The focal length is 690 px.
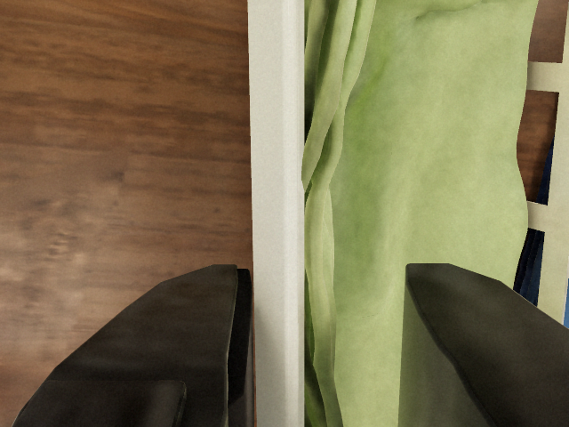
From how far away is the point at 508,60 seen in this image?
138 mm

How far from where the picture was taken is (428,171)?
141 mm

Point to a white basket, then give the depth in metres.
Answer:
[278, 108], 0.068 metres

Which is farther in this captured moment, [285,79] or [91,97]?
[91,97]

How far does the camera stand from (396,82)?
12.6cm

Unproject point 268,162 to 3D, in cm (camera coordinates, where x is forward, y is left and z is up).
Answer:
(7.2, 0.2, 0.5)

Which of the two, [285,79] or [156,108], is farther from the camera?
[156,108]

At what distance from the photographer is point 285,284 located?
0.072 m

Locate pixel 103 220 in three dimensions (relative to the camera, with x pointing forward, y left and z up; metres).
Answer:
(0.156, 0.041, -0.002)

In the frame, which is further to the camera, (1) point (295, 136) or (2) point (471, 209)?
(2) point (471, 209)

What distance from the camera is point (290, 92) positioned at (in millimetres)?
66

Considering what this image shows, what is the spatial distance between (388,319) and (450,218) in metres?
0.025

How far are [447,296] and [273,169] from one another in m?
0.026

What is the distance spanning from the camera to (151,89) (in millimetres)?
150

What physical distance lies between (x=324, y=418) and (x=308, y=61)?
0.155 feet

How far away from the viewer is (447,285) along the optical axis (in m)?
0.084

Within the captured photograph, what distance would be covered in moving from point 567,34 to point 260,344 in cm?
9.8

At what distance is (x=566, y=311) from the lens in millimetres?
175
